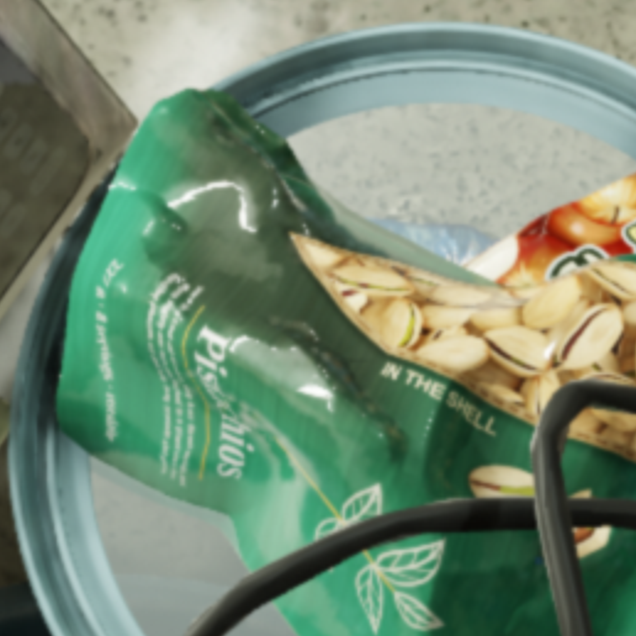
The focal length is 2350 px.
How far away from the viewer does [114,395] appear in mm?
610

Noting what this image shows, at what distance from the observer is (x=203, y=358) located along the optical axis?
0.58m

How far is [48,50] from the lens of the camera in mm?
698

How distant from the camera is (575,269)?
23.48 inches

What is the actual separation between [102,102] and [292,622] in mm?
216

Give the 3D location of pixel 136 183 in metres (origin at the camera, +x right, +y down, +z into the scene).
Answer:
(-0.047, -0.035, 0.611)

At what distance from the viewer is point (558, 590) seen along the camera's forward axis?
40.0 centimetres

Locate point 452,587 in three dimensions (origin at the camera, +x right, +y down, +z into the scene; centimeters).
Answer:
(3.2, 6.4, 56.2)

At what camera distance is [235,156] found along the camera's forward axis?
23.65 inches

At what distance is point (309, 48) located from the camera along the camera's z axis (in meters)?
0.64

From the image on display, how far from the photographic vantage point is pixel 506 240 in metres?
0.62

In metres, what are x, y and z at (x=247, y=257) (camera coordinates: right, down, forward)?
(-0.018, -0.015, 0.592)

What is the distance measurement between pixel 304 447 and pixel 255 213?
6.6 cm

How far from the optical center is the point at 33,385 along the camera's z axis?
2.064ft
